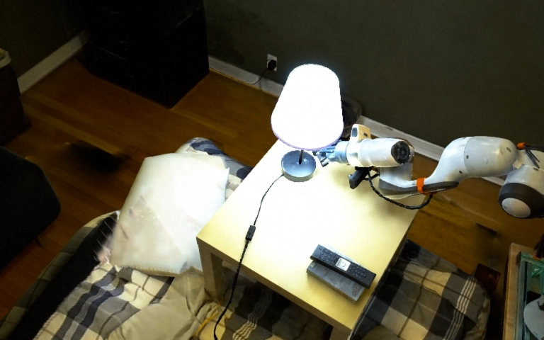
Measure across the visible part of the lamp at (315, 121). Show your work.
Actual size: about 21.6 cm
Endpoints: (271, 126), (342, 119)
Apparent size = sqrt((342 - 271)^2 + (126 - 119)^2) = 71 px
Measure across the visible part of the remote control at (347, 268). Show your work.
Actual size: about 19.0 cm
Endpoints: (313, 251), (372, 281)
Apparent size = sqrt((372 - 313)^2 + (281 - 251)^2) = 66 px
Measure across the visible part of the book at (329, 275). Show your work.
Actual size: about 17.2 cm
Endpoints: (310, 263), (360, 296)
Apparent size = sqrt((360 - 310)^2 + (296 - 263)^2) = 60 px
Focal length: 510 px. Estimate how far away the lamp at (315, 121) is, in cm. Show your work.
Depth = focal length * actual size / apparent size = 510 * 21.6 / 71 = 155.2 cm
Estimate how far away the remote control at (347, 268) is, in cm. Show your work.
Depth = focal length * actual size / apparent size = 510 * 19.0 / 66 = 146.8 cm
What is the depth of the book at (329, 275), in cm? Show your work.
Depth = focal length * actual size / apparent size = 510 * 17.2 / 60 = 146.2 cm
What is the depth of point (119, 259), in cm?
195.2
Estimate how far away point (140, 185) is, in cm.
210.7
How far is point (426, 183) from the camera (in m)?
1.448
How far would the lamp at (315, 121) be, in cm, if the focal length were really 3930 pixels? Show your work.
Depth = focal length * actual size / apparent size = 3930 * 21.6 / 71 = 1195.6 cm
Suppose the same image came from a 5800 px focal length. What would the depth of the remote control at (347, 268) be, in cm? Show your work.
Depth = focal length * actual size / apparent size = 5800 * 19.0 / 66 = 1669.7 cm
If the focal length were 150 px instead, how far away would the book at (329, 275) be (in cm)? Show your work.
Depth = focal length * actual size / apparent size = 150 * 17.2 / 60 = 43.0 cm
